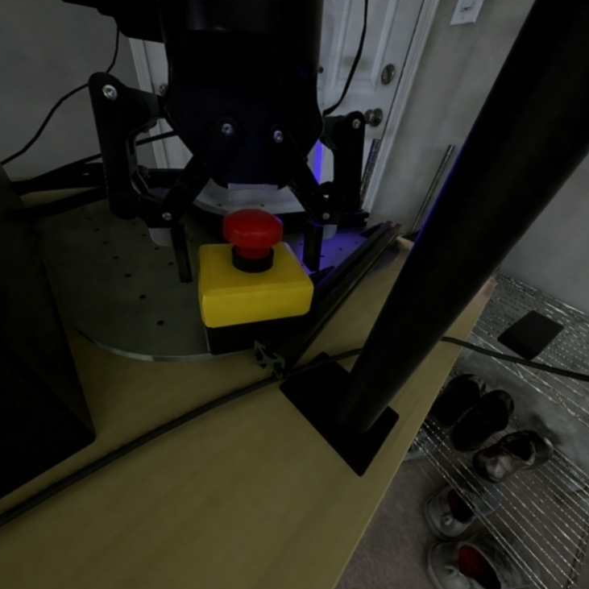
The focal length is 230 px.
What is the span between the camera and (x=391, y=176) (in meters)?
1.017

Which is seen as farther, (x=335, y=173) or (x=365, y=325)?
(x=365, y=325)

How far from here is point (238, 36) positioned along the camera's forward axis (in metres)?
0.086

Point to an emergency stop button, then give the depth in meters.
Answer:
(241,292), 0.139 meters

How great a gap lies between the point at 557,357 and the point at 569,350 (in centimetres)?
3.9

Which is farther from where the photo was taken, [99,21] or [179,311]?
[99,21]

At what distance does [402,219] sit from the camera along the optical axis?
1.032m

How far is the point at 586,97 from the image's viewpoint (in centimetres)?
4.2

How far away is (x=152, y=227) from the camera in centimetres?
13.6

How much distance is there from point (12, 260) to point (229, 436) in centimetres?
15.8

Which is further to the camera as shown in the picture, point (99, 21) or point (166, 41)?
point (99, 21)

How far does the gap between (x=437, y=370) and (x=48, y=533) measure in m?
0.241

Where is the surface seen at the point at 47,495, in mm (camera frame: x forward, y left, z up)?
(106, 110, -89)

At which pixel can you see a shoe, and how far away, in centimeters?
(501, 456), 64.0 centimeters

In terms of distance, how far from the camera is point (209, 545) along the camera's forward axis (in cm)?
10.2

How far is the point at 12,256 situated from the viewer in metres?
0.136

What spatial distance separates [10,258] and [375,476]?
0.235 metres

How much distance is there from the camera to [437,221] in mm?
67

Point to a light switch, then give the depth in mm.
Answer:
(468, 18), 679 mm

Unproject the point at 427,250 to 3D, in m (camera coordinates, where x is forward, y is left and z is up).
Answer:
(0.071, -0.041, 0.014)
